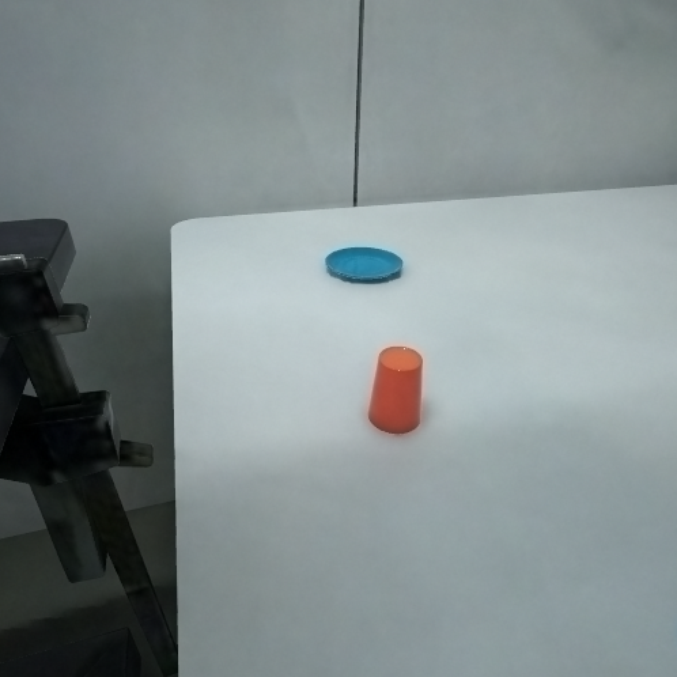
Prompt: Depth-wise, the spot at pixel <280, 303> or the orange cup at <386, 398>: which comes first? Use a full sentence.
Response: In this photo, of the spot at pixel <280, 303> and the orange cup at <386, 398>, the one closer to the camera is the orange cup at <386, 398>.

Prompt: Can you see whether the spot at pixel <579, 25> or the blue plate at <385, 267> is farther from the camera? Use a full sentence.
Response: Of the spot at pixel <579, 25> and the blue plate at <385, 267>, the camera is farther from the spot at pixel <579, 25>.

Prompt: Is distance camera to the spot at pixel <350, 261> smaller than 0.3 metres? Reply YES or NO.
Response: NO

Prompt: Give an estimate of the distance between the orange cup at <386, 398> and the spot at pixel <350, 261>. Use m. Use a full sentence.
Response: As the crow flies, the orange cup at <386, 398> to the spot at pixel <350, 261> is 0.310 metres.

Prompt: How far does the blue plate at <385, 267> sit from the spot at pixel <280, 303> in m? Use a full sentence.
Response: The actual distance between the spot at pixel <280, 303> and the blue plate at <385, 267> is close to 0.156 metres.

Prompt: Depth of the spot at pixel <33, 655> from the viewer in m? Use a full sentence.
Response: The estimated depth of the spot at pixel <33, 655> from the camera is 0.620 metres.

